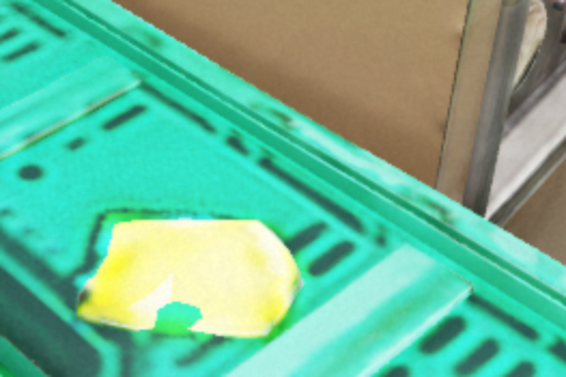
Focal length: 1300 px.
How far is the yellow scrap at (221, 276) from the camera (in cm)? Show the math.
Actual size ~ 7.5 cm
Edges: (99, 268), (303, 282)
Size in the image = sqrt((303 - 99)**2 + (282 - 268)**2) = 204 px
Depth = focal length * actual size / size in the image = 1300 * 7.5 / 204 = 47.8 cm
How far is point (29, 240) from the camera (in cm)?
49.3
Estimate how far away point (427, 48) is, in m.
0.544
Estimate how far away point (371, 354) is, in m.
0.446
